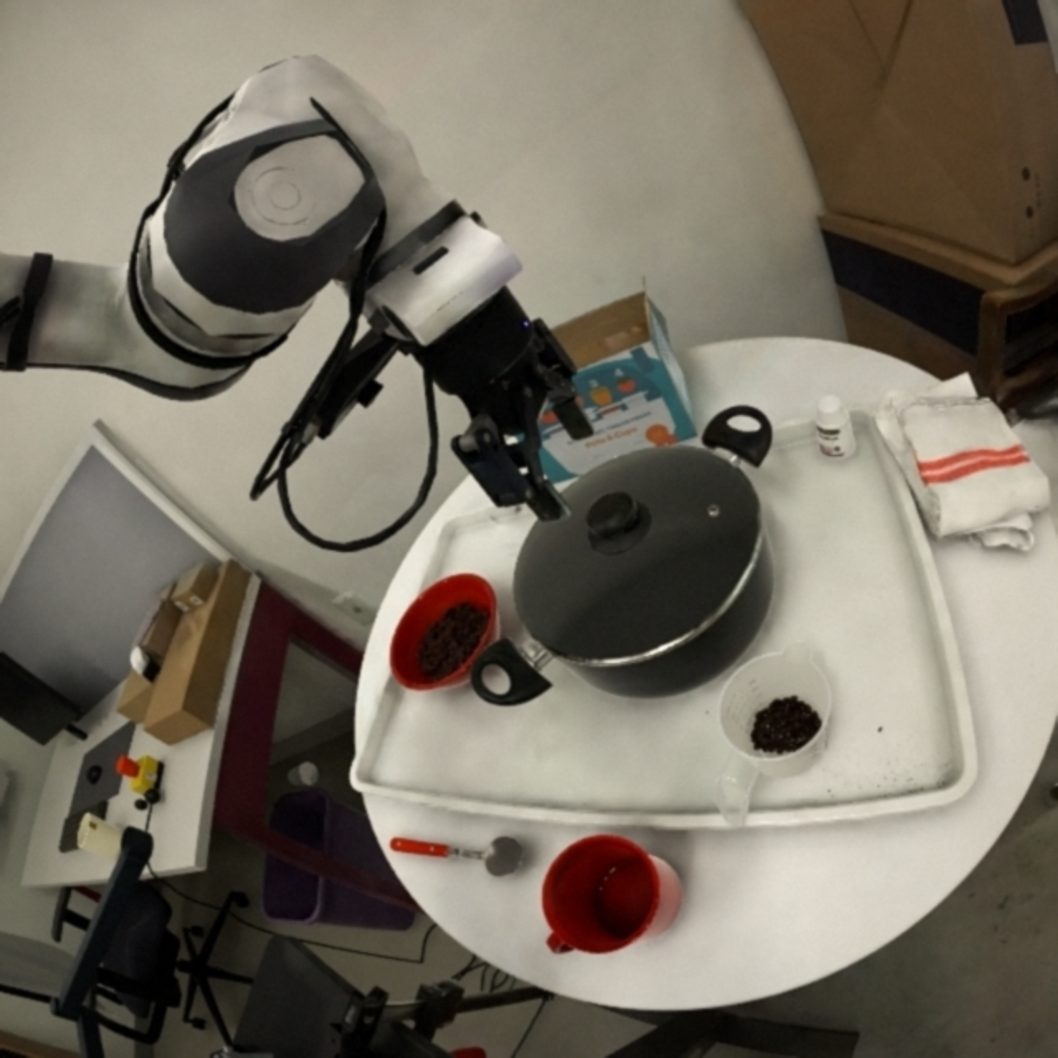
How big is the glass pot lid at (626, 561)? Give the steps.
Actual size: about 23.9 cm
Opposite edges: (517, 616), (757, 496)
Size in the image = sqrt((757 - 517)^2 + (616 - 496)^2) = 268 px
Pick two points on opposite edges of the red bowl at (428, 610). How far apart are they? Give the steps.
Actual size: about 16.1 cm
Opposite edges: (408, 689), (483, 578)
Size in the image = sqrt((483 - 408)^2 + (689 - 578)^2) = 134 px
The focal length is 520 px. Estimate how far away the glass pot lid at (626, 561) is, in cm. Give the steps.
Distance from the camera = focal length * actual size / size in the image = 520 * 23.9 / 268 = 46.4 cm
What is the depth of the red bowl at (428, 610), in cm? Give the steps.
Distance from the camera = focal length * actual size / size in the image = 520 * 16.1 / 134 = 62.5 cm
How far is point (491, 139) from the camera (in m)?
0.769
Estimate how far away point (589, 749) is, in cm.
46.9
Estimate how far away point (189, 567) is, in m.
1.200
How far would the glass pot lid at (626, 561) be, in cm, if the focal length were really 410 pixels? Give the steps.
Distance from the camera = focal length * actual size / size in the image = 410 * 23.9 / 268 = 36.6 cm
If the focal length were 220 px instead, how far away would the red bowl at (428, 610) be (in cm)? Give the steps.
Distance from the camera = focal length * actual size / size in the image = 220 * 16.1 / 134 = 26.4 cm
